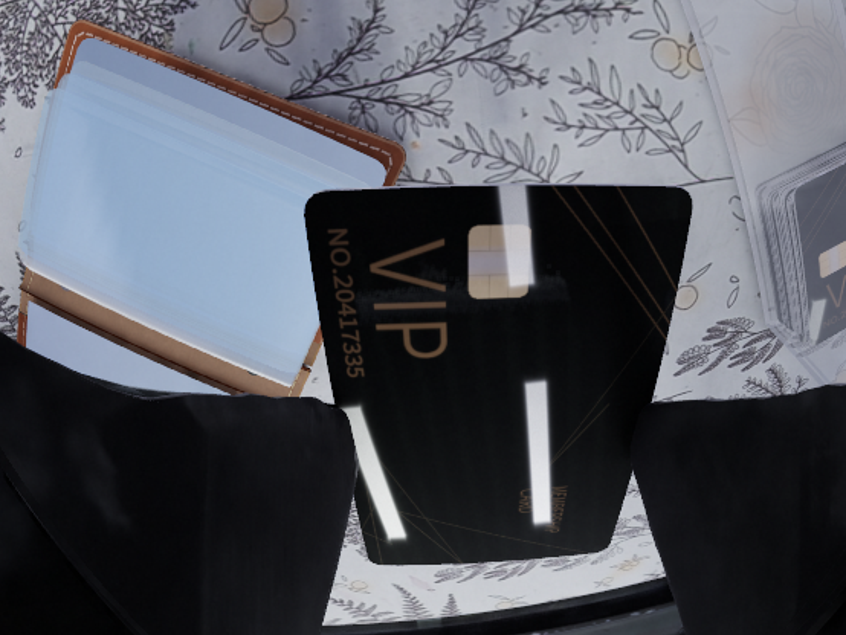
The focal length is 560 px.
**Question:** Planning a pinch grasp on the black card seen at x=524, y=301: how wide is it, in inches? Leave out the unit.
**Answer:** 2.1

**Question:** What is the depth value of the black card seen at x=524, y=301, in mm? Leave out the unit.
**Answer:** 81

